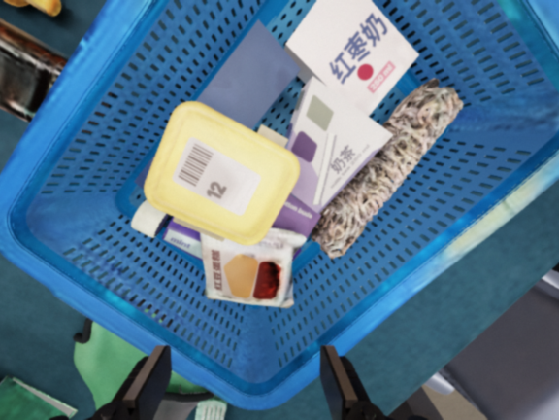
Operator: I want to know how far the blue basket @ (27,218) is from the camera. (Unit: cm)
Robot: 16.2 cm
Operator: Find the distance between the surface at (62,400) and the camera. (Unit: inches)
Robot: 12.2 in
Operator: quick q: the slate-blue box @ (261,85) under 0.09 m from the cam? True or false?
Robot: false
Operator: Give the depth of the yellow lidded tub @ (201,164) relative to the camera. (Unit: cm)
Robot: 15.0 cm
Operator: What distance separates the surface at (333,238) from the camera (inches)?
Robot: 8.9 in
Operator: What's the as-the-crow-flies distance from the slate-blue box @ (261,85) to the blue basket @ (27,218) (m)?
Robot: 0.196 m
